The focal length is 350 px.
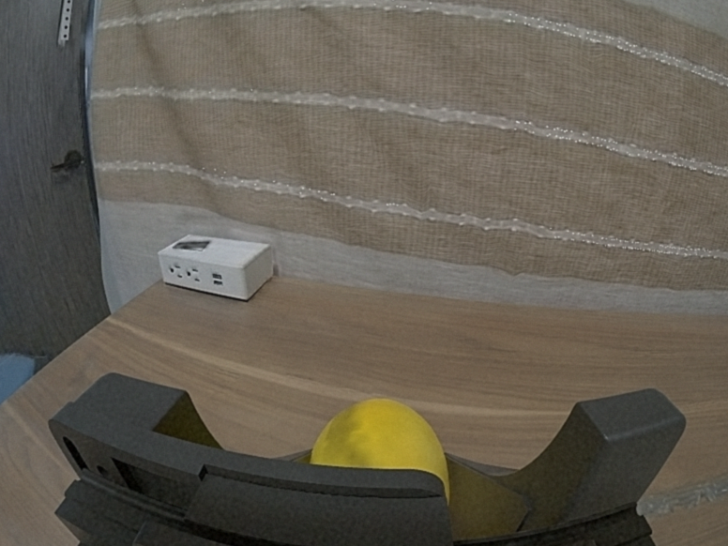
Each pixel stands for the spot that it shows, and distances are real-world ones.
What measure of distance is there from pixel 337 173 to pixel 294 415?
0.250 meters

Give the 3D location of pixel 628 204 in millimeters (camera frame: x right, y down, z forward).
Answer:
(292, -70, 307)

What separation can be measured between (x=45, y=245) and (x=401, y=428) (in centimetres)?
169.6

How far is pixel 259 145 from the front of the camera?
0.384m

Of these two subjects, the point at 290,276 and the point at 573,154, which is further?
the point at 290,276

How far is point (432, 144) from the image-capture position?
33.2 cm

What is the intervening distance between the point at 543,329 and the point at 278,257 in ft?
1.123

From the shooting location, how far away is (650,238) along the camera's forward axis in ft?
1.038

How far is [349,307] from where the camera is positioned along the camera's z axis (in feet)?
1.292

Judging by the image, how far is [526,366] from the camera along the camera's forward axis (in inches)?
11.77

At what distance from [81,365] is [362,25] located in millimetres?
448

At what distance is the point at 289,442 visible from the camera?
232 mm

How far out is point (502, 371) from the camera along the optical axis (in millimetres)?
296

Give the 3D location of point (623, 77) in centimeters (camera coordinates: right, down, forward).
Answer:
(26.5, -19.3, 24.8)

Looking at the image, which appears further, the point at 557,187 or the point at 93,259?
the point at 93,259

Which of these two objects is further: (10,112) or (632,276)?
(10,112)

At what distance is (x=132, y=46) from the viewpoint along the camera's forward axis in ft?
1.149

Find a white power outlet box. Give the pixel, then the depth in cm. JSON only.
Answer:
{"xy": [211, 266], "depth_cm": 38.5}
